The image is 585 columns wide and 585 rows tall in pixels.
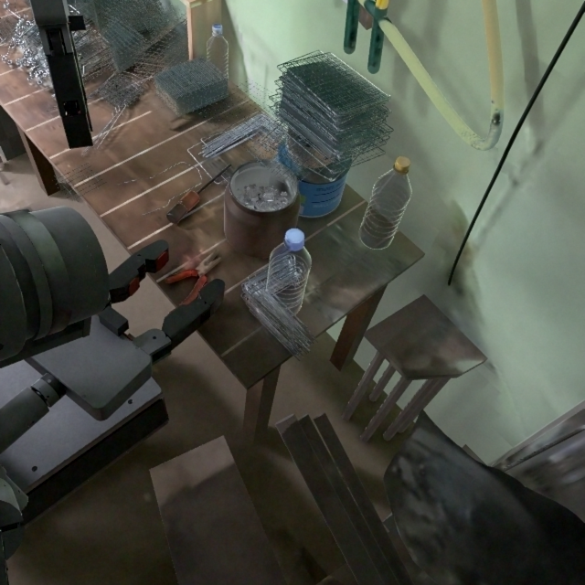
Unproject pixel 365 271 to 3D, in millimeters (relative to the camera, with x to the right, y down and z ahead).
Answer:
(139, -39, 1097)

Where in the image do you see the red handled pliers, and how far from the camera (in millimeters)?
(199, 270), 1049 millimeters

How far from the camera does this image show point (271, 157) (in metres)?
1.23

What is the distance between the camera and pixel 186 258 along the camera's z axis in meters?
1.07

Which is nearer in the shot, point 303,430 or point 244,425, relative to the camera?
point 303,430

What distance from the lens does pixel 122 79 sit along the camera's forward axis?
130.2 cm

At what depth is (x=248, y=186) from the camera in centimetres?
110.2

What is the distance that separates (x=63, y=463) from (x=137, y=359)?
32.6cm

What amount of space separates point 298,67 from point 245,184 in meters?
0.23

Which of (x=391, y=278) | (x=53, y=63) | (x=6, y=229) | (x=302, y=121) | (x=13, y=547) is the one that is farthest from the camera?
(x=391, y=278)

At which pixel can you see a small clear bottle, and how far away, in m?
(221,50), 1.244 m

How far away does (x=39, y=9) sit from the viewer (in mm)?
837

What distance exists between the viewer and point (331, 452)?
44.64 inches

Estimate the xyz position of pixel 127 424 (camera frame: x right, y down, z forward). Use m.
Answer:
(-0.319, 0.255, 1.108)

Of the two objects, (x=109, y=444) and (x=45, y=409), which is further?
(x=109, y=444)

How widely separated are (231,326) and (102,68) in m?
0.73

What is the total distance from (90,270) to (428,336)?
89.0 cm

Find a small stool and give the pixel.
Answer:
(433, 358)

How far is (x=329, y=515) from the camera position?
1083 mm

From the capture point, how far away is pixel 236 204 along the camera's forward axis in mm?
994
